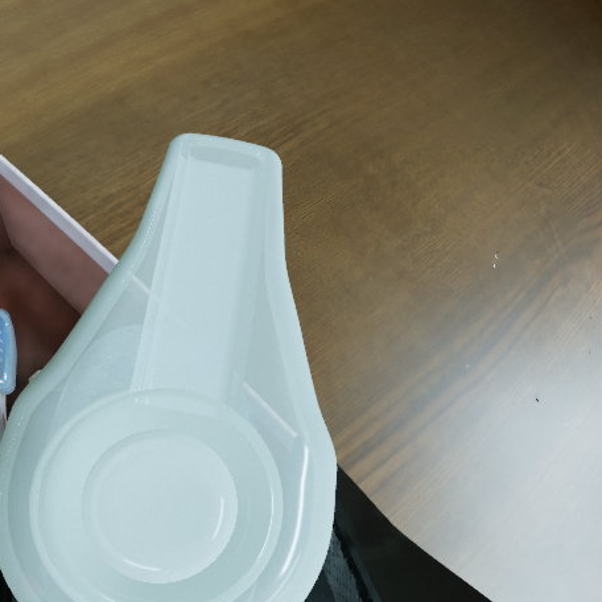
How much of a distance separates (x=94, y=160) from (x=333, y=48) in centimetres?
19.6

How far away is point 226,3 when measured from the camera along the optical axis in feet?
1.227

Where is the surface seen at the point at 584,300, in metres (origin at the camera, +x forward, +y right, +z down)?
(0.375, 0.203, -0.002)

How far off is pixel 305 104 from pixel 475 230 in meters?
0.135

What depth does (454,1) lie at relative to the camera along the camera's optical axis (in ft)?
1.516

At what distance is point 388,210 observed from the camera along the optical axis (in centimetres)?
34.4

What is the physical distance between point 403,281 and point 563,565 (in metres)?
0.199

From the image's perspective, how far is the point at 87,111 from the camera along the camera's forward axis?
0.307 m

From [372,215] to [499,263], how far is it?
3.64 inches

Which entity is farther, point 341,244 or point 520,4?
point 520,4

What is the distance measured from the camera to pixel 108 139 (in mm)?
304

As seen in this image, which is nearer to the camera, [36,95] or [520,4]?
[36,95]

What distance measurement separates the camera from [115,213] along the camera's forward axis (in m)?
0.289

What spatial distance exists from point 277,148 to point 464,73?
19.2 centimetres

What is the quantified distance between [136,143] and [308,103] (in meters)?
0.117

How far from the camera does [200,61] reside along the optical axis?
34.5 cm

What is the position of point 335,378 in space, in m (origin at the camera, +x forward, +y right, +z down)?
(0.294, 0.019, 0.039)

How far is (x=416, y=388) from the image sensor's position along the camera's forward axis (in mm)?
307

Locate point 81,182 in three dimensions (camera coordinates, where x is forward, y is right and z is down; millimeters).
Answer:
(289, -117, -66)

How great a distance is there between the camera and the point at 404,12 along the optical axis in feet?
1.412
